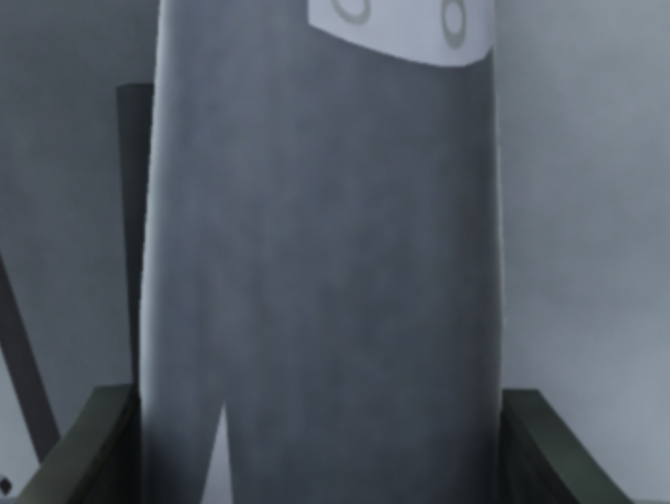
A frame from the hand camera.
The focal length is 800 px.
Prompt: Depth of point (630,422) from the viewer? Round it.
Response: 16 cm

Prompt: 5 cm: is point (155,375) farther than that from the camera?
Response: yes

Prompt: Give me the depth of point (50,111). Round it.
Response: 18 cm

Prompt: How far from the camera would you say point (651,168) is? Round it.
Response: 15 cm

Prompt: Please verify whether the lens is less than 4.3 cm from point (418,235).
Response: no

